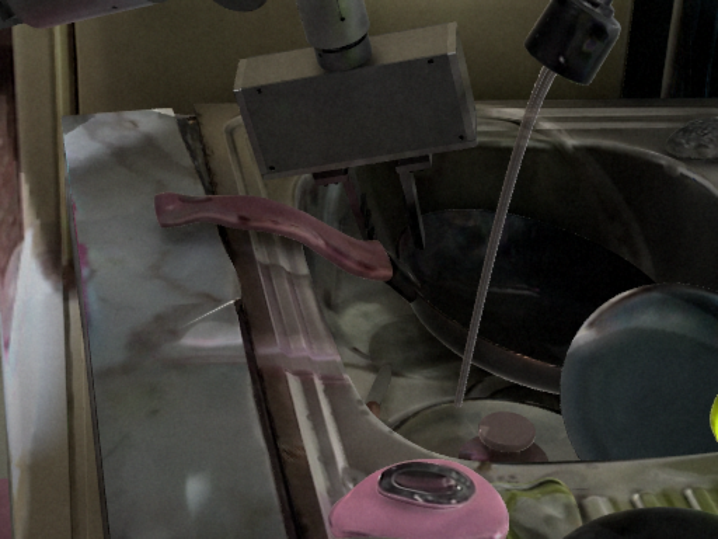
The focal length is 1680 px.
Depth reading at the black frying pan @ [453, 292]? Answer: 1.36m
I'm checking: pixel [692, 187] further than 2m from the camera? Answer yes or no. Answer: No
What's the z-distance of the tap spout @ [565, 44] from the camera? Answer: 1.07m
